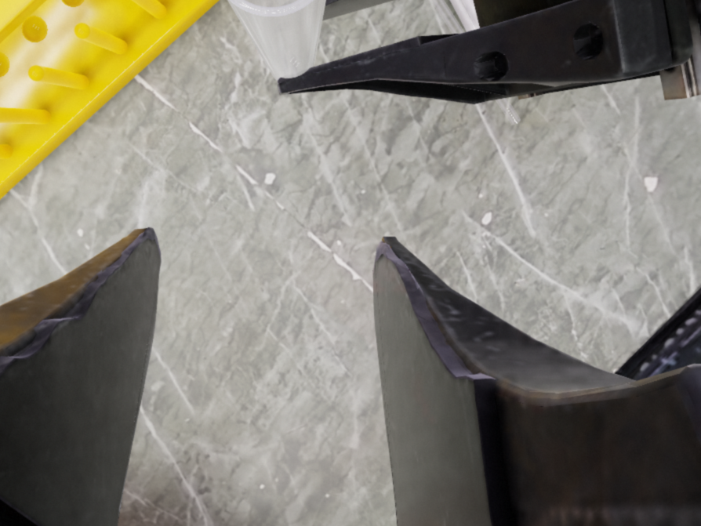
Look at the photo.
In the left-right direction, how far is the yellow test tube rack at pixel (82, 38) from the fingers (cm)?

10.6 left

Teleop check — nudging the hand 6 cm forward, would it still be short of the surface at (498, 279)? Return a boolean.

true

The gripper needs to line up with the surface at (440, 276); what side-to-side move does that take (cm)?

9.5 right

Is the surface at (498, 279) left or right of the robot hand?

right

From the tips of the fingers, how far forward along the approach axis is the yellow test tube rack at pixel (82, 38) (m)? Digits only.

0.179

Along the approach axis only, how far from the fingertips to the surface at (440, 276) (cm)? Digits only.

13.6

